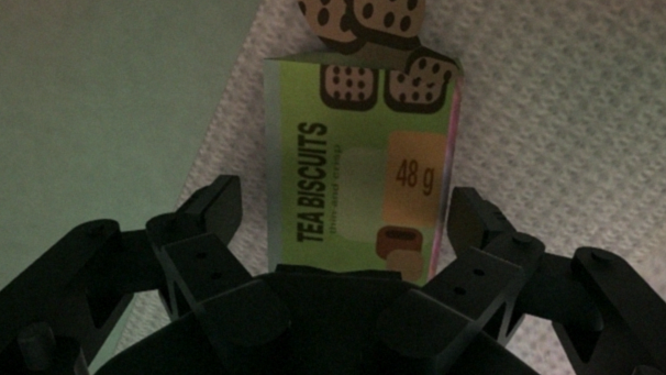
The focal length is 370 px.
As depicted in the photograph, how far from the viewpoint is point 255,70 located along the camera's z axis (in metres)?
0.181

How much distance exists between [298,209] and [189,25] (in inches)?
34.04

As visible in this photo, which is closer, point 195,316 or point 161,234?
point 195,316

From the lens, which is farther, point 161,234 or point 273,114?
point 273,114

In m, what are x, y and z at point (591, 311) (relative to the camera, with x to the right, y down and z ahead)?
(0.067, 0.032, 0.096)

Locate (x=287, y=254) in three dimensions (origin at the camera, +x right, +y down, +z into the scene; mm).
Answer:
(-21, 30, 166)

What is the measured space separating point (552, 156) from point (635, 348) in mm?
139

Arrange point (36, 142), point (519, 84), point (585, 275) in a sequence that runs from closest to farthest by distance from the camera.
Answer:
point (585, 275)
point (519, 84)
point (36, 142)

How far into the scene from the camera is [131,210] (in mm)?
1066

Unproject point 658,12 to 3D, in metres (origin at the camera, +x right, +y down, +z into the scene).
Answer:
(0.143, -0.077, 0.163)

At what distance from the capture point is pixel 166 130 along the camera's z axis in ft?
3.167

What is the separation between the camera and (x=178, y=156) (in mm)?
993

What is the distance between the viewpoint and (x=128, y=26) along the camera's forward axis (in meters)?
0.870

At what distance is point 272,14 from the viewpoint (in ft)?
0.561

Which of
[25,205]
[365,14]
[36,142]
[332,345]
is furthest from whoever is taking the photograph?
[25,205]

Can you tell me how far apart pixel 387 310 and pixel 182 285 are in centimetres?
4.2

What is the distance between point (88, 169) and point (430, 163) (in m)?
1.132

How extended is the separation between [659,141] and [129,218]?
117.7 centimetres

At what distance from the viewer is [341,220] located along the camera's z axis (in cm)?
15.9

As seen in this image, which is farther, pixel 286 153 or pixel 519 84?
pixel 519 84

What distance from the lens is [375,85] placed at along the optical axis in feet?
0.453

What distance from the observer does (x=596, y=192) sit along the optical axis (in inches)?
7.76

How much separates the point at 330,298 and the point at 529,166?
0.157 meters
